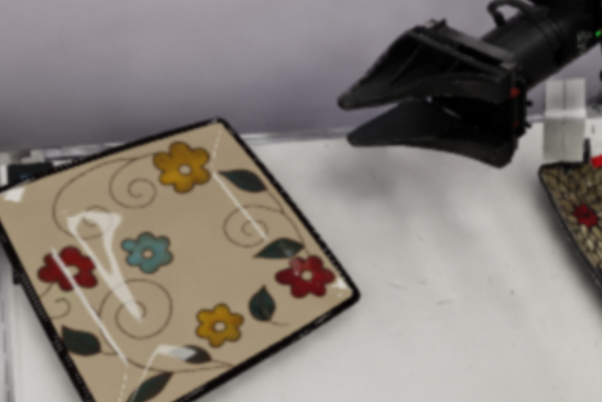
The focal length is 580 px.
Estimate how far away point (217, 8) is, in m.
0.49
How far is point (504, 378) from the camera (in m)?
0.46
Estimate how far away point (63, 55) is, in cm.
48.3
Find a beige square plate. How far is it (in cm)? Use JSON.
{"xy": [150, 301], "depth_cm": 42.1}
